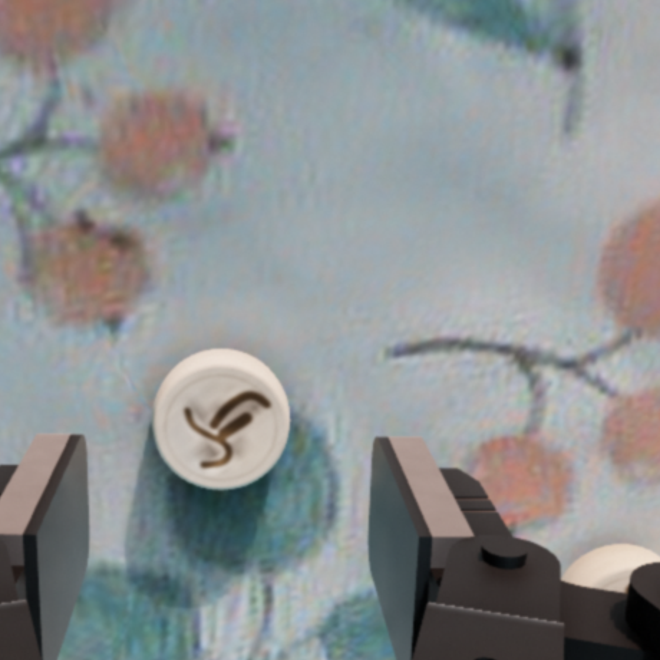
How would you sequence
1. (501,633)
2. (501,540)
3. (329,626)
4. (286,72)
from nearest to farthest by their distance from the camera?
(501,633)
(501,540)
(286,72)
(329,626)

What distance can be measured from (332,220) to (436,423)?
44 mm

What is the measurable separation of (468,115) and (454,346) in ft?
0.137

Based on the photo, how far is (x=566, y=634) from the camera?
11.0 cm

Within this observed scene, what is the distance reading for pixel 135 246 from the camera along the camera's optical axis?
0.607ft

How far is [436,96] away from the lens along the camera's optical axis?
0.183 meters

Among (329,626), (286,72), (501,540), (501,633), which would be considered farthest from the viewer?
(329,626)

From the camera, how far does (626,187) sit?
18.9 cm

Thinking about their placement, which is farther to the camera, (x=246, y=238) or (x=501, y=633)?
(x=246, y=238)

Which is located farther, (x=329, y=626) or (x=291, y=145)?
(x=329, y=626)

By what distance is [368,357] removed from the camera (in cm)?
19.4

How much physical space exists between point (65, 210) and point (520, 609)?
0.371ft

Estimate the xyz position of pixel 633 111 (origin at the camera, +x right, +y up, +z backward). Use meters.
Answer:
(0.052, 0.038, -0.186)

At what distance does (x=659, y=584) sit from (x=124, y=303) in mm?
110

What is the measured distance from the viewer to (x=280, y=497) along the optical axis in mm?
200

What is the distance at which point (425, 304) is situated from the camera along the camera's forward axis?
0.630 feet

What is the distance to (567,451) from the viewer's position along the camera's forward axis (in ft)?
0.661

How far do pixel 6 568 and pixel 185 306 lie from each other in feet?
0.286

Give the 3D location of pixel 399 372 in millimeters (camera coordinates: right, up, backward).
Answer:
(13, -8, -195)

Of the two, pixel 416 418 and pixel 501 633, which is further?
pixel 416 418

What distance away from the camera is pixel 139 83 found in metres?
0.178

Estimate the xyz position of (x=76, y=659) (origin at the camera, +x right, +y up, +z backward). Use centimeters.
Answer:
(-5.1, -6.7, -20.5)

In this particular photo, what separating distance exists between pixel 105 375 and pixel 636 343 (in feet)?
0.323
